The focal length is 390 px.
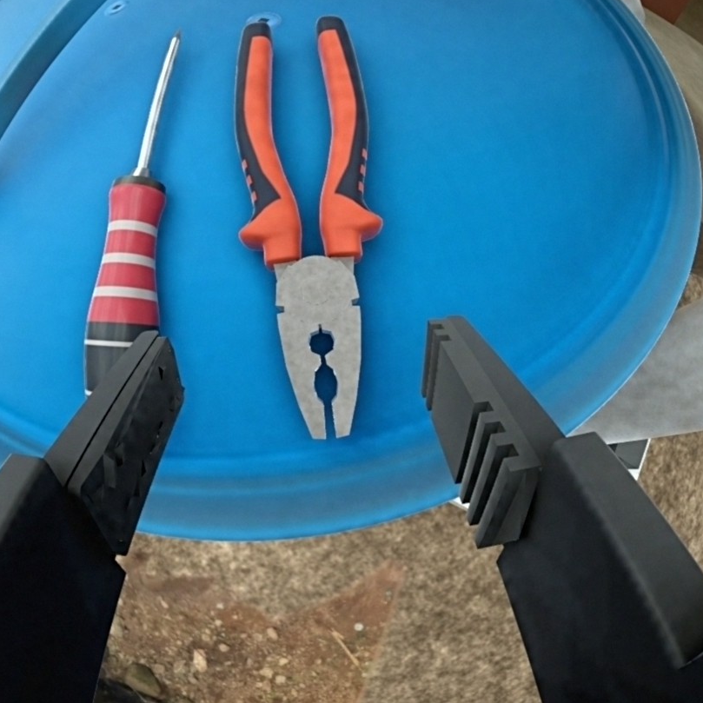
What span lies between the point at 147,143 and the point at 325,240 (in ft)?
0.296

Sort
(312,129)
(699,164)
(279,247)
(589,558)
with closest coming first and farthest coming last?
(589,558) < (279,247) < (312,129) < (699,164)

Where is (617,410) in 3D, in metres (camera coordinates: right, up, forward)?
(0.376, -0.088, 0.463)

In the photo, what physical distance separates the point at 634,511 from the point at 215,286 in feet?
0.477

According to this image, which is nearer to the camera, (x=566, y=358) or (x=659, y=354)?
(x=566, y=358)

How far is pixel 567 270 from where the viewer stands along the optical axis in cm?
16.2

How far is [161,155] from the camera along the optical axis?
0.465 ft

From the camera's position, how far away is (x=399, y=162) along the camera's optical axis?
0.149 meters

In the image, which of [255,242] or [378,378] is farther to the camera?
[378,378]

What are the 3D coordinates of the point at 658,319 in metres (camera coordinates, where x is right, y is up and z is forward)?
(0.150, 0.013, 0.150)

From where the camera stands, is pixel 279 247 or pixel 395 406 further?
pixel 395 406

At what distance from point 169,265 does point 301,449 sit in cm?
8.9

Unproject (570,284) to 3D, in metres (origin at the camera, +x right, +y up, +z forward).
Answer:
(0.103, 0.030, 0.163)

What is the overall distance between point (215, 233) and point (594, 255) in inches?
6.96

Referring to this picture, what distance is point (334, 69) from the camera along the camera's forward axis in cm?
12.9

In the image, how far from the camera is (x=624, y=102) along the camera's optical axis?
181 mm

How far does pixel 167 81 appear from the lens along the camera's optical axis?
13.3 cm

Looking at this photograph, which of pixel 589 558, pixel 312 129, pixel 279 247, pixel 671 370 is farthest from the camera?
pixel 671 370

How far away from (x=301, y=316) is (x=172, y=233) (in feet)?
0.221

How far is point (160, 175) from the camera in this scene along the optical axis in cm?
14.1

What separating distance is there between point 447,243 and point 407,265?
0.065ft

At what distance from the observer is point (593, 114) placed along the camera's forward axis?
169mm

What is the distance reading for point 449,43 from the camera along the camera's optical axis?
0.158 metres
